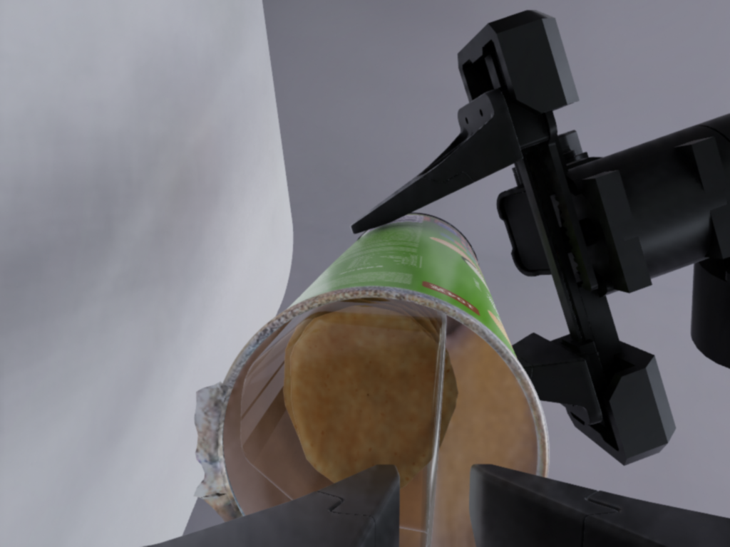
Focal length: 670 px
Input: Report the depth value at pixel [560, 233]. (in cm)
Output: I'd say 28.7 centimetres.
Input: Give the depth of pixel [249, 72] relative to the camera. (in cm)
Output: Roughly 40.9 centimetres from the viewpoint.
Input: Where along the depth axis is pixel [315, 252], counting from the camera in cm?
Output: Its depth is about 105.1 centimetres.
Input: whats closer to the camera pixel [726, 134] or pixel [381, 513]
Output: Pixel [381, 513] is closer.
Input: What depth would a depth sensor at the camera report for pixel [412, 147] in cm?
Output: Somewhere near 123.2 centimetres.
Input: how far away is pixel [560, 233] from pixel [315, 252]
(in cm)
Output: Roughly 78.1 centimetres in a straight line.
